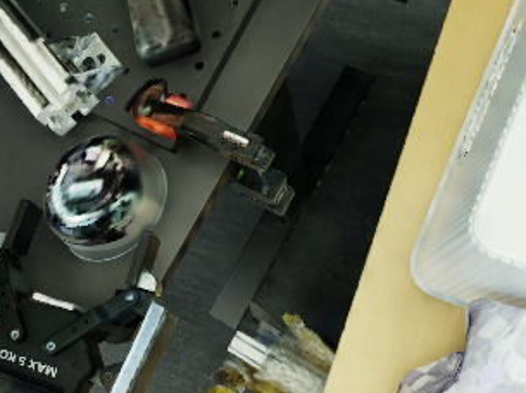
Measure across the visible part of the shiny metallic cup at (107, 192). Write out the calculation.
Physical span ~ 8.3 cm
Opposite edges: (61, 239), (148, 152)
Span in pixels = sqrt((148 - 61)**2 + (239 - 152)**2) = 123 px
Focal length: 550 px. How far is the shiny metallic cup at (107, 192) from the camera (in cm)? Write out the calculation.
Distance = focal length * physical span / span in pixels = 550 * 8.3 / 123 = 37.1 cm
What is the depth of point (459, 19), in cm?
45.9
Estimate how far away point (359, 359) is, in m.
0.441
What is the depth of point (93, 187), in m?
0.349
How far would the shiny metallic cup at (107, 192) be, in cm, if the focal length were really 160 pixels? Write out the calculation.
Distance = focal length * physical span / span in pixels = 160 * 8.3 / 123 = 10.8 cm
